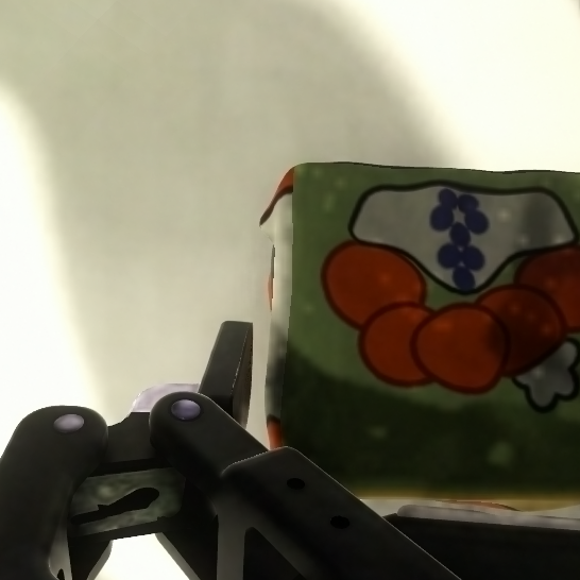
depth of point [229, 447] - 11 cm
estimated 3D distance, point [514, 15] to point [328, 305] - 18 cm
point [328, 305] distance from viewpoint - 15 cm
